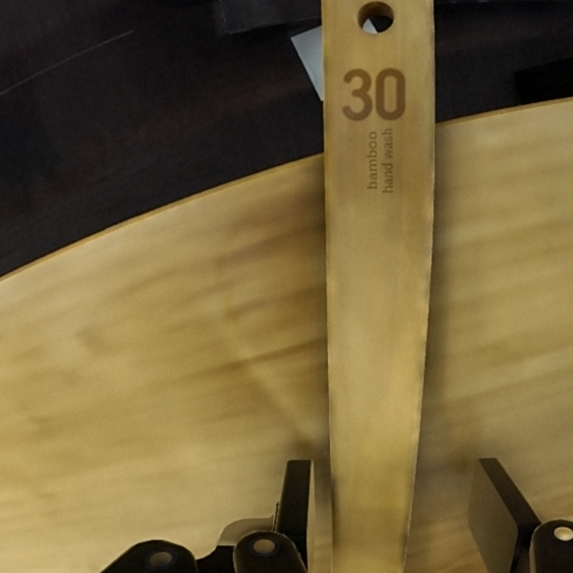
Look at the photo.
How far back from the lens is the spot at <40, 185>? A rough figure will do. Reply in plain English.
Seen from the camera, the spot at <40, 185> lies at a depth of 92 cm.
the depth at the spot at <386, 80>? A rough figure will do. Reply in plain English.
The spot at <386, 80> lies at roughly 10 cm from the camera.
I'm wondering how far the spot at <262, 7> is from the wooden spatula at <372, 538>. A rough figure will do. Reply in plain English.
As the crow flies, the wooden spatula at <372, 538> to the spot at <262, 7> is 81 cm.
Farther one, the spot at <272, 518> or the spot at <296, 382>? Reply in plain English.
Of the pair the spot at <272, 518> and the spot at <296, 382>, the one farther out is the spot at <296, 382>.
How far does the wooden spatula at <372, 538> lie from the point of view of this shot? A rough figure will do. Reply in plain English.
The camera is separated from the wooden spatula at <372, 538> by 11 cm.
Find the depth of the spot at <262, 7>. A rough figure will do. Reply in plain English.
Judging by eye, the spot at <262, 7> is 73 cm from the camera.
